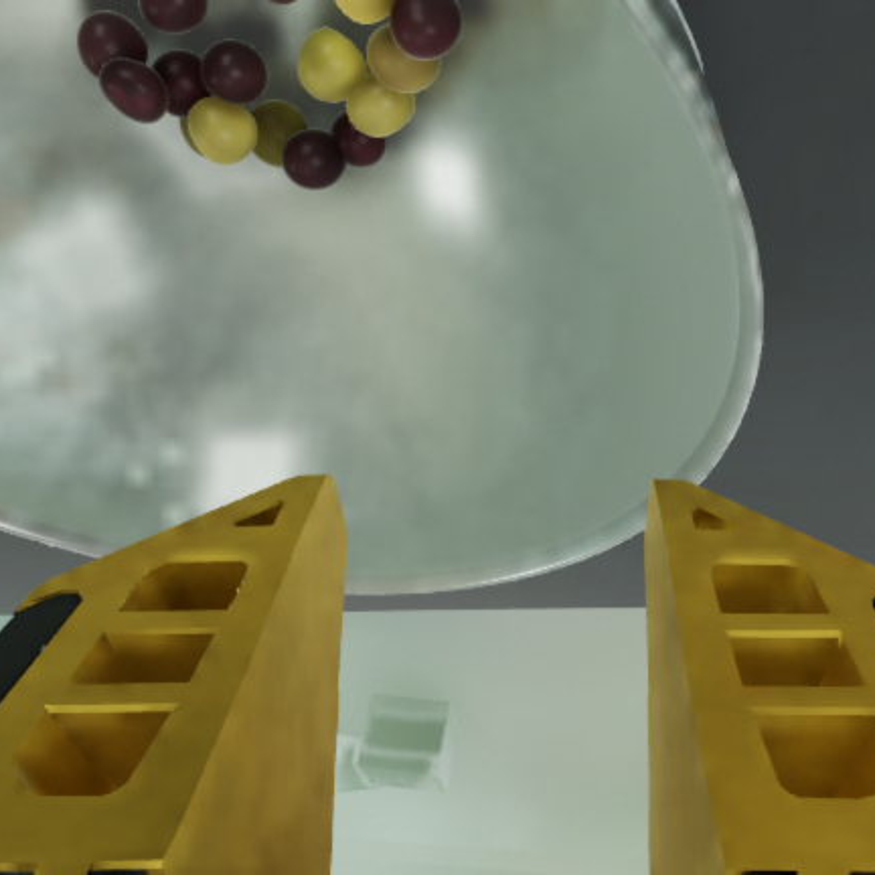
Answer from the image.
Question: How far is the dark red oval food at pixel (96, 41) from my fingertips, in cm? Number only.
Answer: 14.9

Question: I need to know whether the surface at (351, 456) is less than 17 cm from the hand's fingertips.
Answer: yes

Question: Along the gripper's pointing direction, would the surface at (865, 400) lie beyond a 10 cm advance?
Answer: yes

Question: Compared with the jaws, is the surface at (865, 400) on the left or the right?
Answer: right

